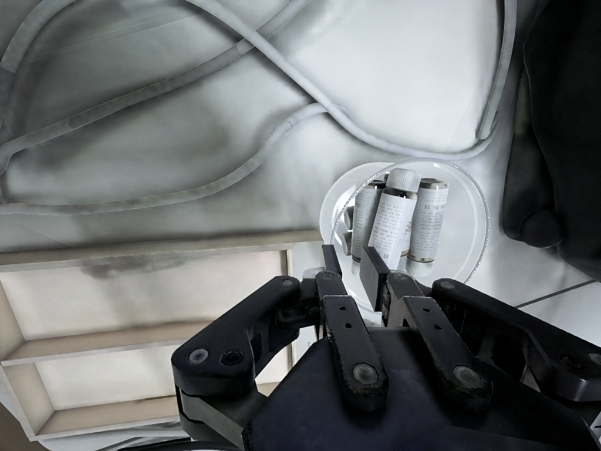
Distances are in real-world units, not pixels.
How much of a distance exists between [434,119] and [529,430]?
23.1cm

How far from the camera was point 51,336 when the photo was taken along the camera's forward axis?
25.2 centimetres

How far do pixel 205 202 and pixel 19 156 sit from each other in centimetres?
13.6

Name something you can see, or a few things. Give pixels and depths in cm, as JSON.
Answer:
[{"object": "white bottle", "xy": [385, 226], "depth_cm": 18.8}, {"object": "power strip cable", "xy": [234, 53], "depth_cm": 19.0}]

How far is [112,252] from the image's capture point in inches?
8.51

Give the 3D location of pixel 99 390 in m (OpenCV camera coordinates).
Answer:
(-0.203, 0.167, 0.277)

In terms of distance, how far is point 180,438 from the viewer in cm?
31.2

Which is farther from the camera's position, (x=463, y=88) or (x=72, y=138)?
(x=463, y=88)

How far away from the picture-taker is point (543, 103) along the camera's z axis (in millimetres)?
219

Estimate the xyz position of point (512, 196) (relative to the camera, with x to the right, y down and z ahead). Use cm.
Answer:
(20.2, -2.8, 26.1)

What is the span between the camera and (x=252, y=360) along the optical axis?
0.077 m

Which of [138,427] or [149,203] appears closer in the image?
[149,203]

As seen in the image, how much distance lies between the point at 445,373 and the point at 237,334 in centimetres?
5.9

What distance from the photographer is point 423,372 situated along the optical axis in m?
0.076

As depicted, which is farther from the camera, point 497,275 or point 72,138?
point 497,275

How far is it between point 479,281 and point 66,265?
0.383m

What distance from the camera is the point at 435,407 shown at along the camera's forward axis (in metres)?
0.066

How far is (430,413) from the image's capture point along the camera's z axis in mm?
65
